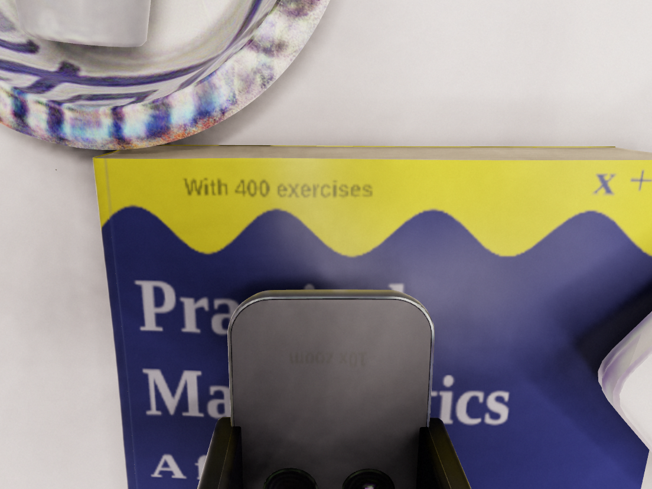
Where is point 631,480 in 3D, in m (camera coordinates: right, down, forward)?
(0.105, 0.081, 0.178)

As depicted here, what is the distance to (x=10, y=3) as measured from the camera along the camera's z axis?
17.1 centimetres

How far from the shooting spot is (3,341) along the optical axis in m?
0.208

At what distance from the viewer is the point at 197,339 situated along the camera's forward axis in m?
0.163

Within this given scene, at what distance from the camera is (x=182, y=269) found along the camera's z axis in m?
0.157

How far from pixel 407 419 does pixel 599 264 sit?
8.4cm

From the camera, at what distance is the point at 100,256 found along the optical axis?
200 millimetres

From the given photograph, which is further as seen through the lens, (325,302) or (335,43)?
(335,43)

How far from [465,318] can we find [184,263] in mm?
90

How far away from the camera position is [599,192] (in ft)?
0.497

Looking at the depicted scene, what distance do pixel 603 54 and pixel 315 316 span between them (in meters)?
0.154

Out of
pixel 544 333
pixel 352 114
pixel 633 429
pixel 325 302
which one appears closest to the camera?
pixel 325 302

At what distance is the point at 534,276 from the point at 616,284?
26 millimetres

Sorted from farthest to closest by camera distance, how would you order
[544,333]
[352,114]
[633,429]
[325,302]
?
[352,114], [544,333], [633,429], [325,302]

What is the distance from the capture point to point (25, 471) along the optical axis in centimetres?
22.5

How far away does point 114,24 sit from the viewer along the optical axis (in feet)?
0.479

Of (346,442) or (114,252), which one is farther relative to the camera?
(114,252)

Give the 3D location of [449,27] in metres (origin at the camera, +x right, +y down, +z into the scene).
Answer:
(0.044, -0.077, 0.182)

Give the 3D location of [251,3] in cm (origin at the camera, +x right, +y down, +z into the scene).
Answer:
(-2.5, -8.2, 17.2)

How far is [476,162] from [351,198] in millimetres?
37

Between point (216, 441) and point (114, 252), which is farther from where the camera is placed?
point (114, 252)

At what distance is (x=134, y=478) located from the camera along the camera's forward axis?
17.8cm

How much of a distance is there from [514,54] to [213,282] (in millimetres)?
134
